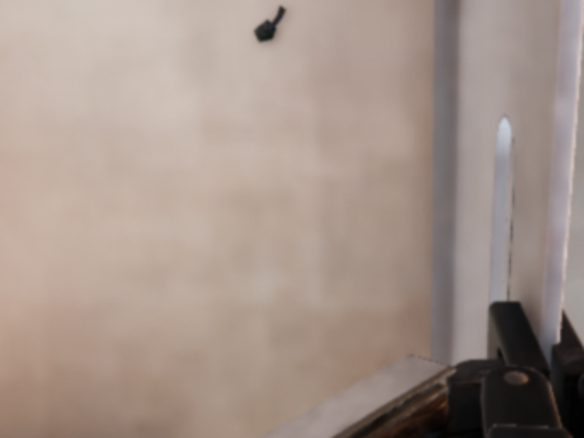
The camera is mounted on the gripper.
What's the z-distance of the spot at pixel (x=217, y=287) from the camera? Answer in millimeters.
315
Depth of the spot at pixel (x=215, y=314) from the viewer? Answer in millimeters.
319
Looking at this photo, what's the depth of the spot at pixel (x=572, y=351)? Answer in millimeters.
130
which is deeper the spot at pixel (x=312, y=329) or the spot at pixel (x=562, y=353)
spot at pixel (x=312, y=329)
Less than 500 mm between the lens and the spot at pixel (x=38, y=115)? Write 1 for yes and 0 for no.
1
distance from camera to the spot at pixel (x=462, y=365)? Answer in millimeters.
133
